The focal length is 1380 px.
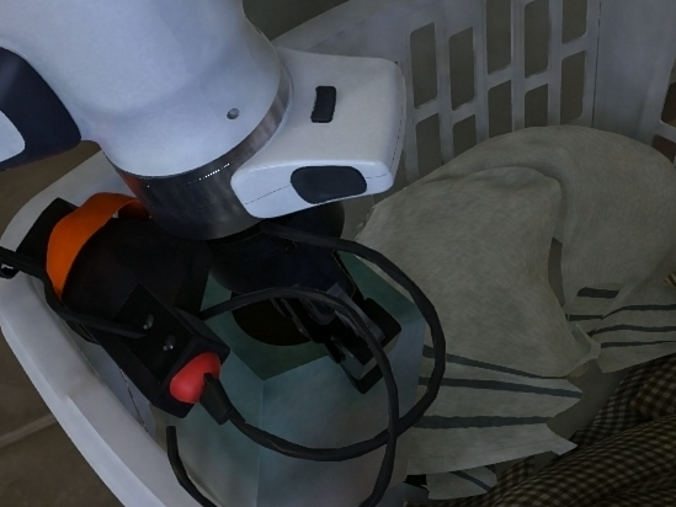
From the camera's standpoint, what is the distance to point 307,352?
2.432 feet

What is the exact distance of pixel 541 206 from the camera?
95.9cm

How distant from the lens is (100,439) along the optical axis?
643mm

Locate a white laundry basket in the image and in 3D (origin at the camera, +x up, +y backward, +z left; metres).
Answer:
[629,63], at (0.143, -1.037, -0.219)

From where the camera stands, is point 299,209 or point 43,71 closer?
point 43,71

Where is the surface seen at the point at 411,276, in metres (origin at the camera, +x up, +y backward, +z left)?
(-0.015, -0.916, -0.049)

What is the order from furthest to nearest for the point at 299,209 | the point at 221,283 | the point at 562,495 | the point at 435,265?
the point at 435,265 > the point at 562,495 > the point at 221,283 > the point at 299,209

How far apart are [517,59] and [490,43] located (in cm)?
8.0

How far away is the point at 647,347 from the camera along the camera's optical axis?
977mm

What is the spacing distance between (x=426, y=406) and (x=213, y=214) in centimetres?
12.6

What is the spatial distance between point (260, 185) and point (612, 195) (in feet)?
1.508

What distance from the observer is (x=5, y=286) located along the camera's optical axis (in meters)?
0.719

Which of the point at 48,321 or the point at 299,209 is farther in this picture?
the point at 48,321

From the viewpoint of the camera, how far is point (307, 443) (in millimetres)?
769

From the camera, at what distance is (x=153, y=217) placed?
24.69 inches

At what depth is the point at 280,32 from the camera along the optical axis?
933 millimetres

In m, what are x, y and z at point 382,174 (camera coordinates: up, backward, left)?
(0.034, -0.586, -0.019)

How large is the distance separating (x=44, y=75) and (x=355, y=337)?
0.675 feet
